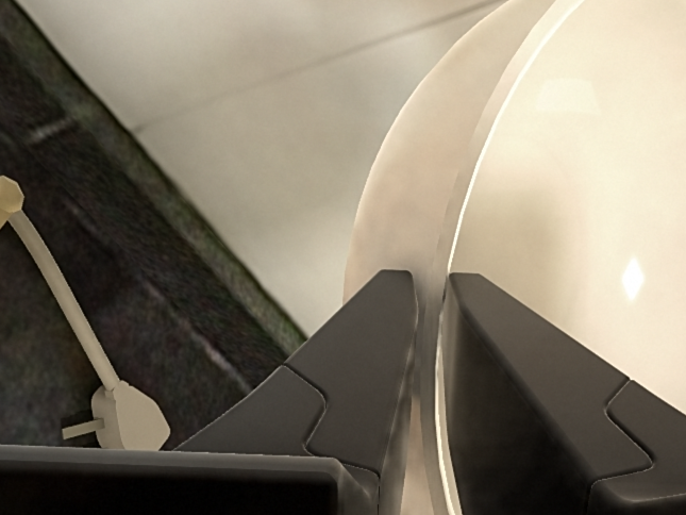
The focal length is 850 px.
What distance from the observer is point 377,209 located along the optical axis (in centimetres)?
11.7

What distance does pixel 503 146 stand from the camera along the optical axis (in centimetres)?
16.4

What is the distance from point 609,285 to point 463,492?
0.106 m

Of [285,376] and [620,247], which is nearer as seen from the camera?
[285,376]

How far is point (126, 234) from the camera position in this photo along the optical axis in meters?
0.509

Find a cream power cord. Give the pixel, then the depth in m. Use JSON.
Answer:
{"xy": [116, 419], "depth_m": 0.466}

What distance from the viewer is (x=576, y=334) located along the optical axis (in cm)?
18.5

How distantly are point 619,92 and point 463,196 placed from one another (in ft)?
0.272

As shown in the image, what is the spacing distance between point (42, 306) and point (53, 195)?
0.064m

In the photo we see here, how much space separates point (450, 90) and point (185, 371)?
460 mm

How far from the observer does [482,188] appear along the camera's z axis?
16.2 centimetres

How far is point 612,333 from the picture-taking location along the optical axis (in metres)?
0.187

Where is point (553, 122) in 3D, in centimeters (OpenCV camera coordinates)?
(4.2, -2.7, 16.9)

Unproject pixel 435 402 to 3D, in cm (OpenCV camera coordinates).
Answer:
(1.1, 1.7, 10.4)

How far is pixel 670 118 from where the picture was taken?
0.567 ft

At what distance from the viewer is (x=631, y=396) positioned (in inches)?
2.80

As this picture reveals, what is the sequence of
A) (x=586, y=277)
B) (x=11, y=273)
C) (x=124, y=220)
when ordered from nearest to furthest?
(x=586, y=277) < (x=11, y=273) < (x=124, y=220)
